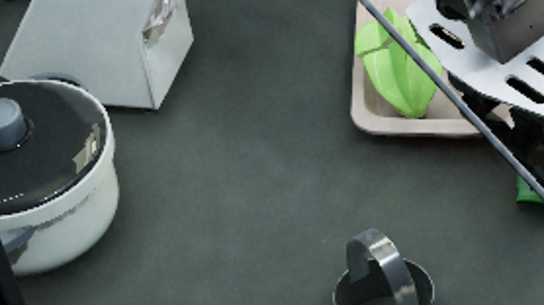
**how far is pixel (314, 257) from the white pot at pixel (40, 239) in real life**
6.0 in.

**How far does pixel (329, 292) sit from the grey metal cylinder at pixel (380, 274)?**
1.4 in.

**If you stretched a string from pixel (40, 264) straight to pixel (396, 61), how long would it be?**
9.7 in.

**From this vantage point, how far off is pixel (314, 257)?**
33.1 in.

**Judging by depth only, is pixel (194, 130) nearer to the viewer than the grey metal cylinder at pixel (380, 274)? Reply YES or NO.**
NO.

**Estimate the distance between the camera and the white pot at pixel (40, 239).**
32.8 in.

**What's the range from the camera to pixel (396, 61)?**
35.5 in.

